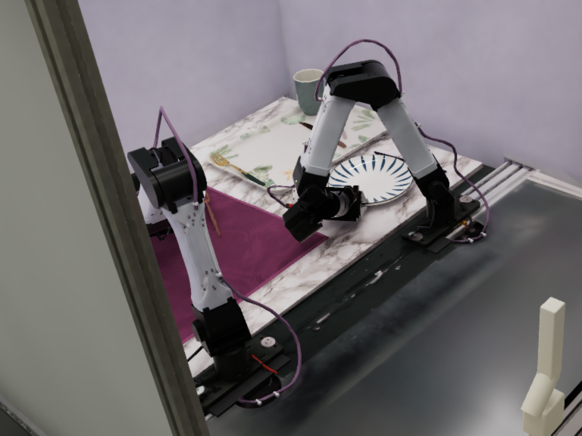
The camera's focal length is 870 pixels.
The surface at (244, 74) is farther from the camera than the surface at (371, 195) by 0.41 meters.
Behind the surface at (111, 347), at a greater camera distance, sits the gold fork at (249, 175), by 1.14 meters.
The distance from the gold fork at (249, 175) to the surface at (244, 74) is 0.40 meters.
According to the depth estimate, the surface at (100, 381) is 1.16 meters from the camera.
